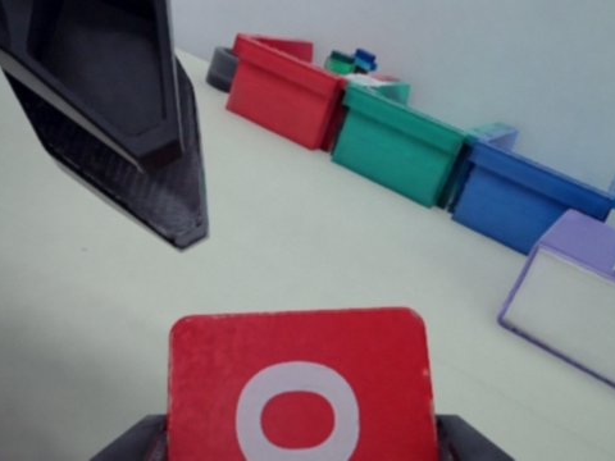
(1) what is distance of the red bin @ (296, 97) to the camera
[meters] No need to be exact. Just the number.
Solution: 0.64
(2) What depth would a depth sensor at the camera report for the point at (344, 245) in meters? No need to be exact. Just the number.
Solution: 0.46
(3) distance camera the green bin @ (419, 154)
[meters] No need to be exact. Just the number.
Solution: 0.59
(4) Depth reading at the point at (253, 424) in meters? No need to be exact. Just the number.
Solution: 0.08
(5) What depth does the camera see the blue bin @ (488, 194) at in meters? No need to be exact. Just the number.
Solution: 0.57
